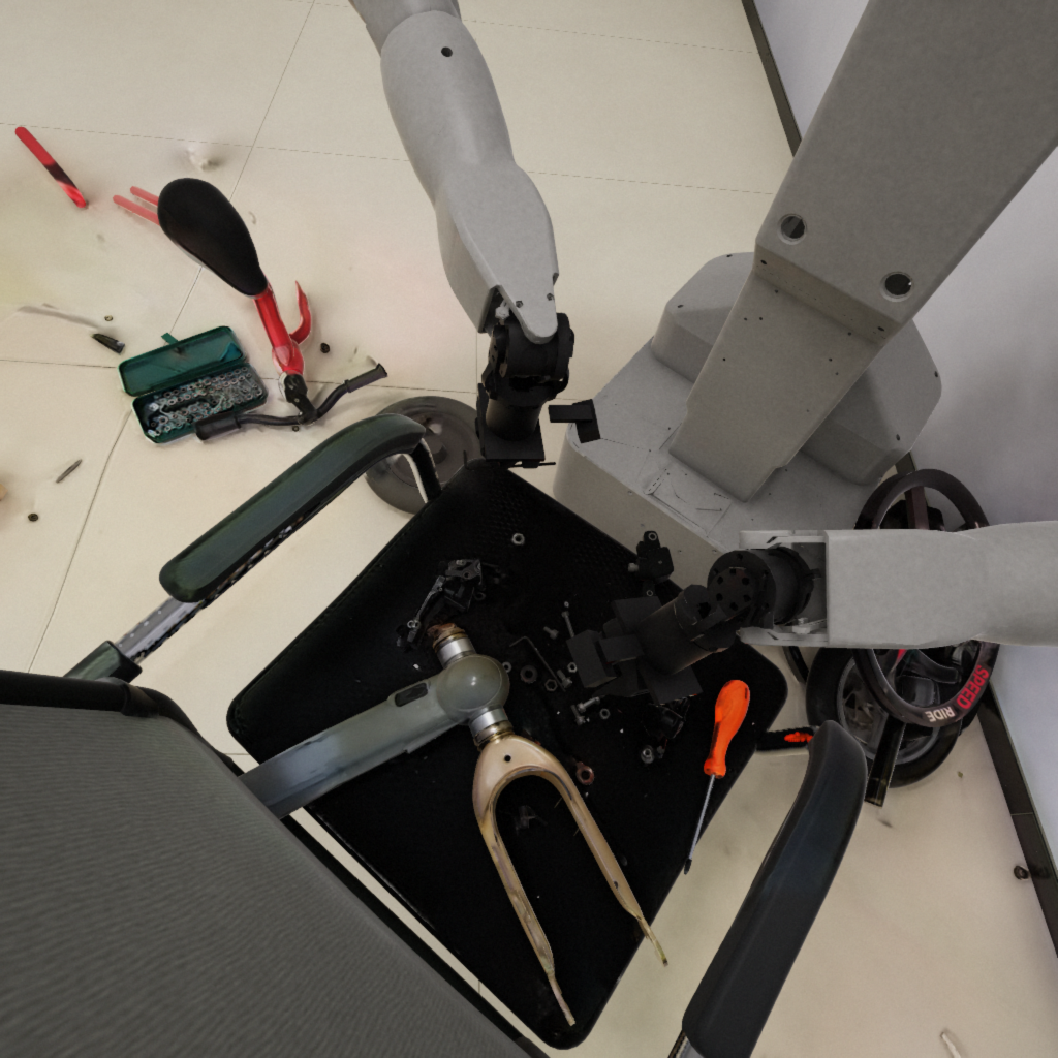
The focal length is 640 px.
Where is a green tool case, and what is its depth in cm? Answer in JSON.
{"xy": [168, 372], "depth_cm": 138.5}
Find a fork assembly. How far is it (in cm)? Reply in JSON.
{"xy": [366, 738], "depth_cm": 63.1}
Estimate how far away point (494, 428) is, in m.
0.688
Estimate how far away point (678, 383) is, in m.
1.200
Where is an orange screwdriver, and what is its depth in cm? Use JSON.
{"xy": [727, 724], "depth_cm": 67.7}
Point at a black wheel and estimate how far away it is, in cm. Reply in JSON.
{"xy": [876, 680], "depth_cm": 95.6}
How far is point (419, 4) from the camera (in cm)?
59.2
